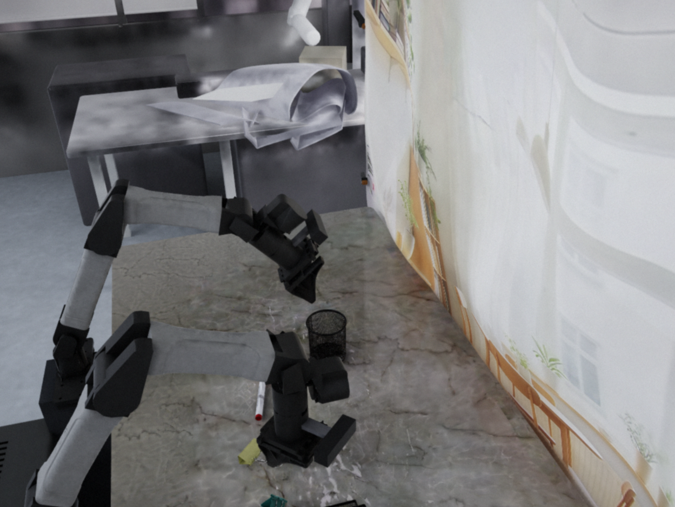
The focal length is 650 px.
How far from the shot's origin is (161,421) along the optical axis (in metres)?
1.312

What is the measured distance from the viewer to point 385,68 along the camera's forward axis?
1675 millimetres

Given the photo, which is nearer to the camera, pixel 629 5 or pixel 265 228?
pixel 629 5

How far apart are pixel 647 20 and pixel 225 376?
108.8cm

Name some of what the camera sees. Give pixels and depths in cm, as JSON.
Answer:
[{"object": "black mesh pen cup", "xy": [340, 351], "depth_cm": 147.4}]

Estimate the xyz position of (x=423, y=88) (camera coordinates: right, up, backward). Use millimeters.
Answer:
(176, 337, -1320)

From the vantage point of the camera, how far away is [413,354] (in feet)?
4.809

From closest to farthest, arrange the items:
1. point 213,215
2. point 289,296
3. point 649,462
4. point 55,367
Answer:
point 649,462 < point 213,215 < point 55,367 < point 289,296

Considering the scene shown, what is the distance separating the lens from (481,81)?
3.513ft

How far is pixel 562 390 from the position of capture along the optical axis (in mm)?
1088

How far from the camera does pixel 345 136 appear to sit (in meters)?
2.978

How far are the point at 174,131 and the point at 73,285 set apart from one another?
1497mm

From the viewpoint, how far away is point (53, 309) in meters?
2.875

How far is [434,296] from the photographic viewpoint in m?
1.648

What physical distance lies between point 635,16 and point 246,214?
2.601ft

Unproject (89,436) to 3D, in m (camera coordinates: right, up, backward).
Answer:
(-0.359, -0.265, -0.937)

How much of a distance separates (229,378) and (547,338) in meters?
0.697

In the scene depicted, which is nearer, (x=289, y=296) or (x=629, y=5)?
(x=629, y=5)
